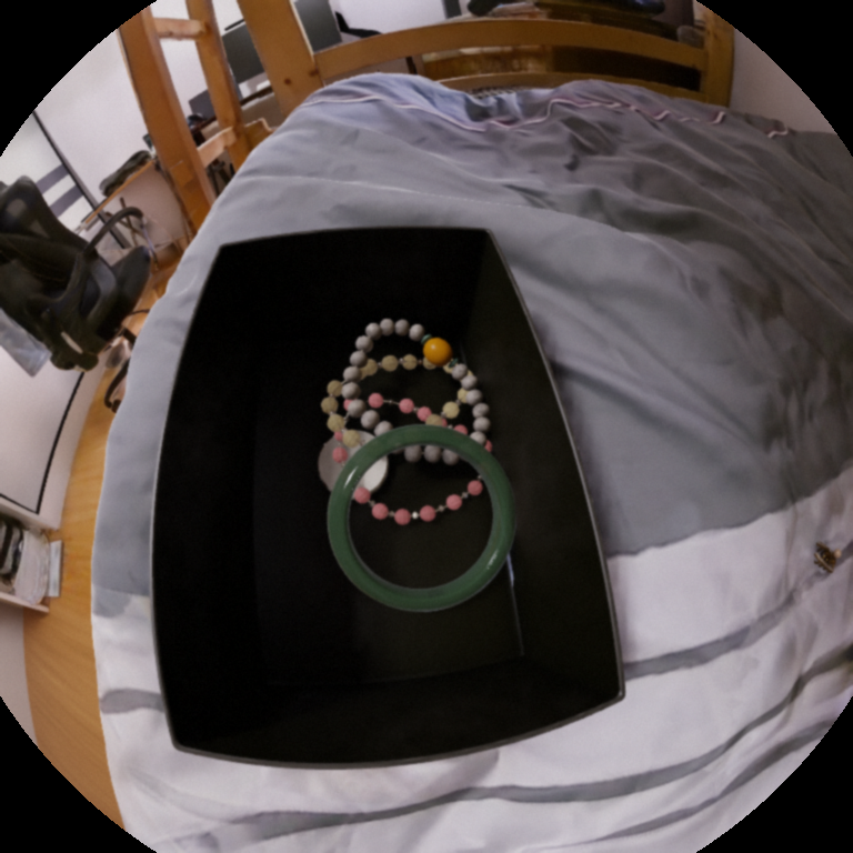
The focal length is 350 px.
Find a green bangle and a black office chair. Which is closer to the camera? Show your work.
Green bangle: pixel (470, 452), depth ≈ 13.2 cm
Black office chair: pixel (84, 285), depth ≈ 67.5 cm
Comparison: 13.2 < 67.5
Closer to the camera: green bangle
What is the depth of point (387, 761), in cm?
5.3
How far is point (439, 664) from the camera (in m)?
0.12
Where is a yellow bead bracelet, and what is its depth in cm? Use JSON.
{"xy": [335, 389], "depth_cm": 15.6}
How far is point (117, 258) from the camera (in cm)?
79.1
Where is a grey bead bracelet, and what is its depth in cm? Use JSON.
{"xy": [432, 350], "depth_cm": 15.7}
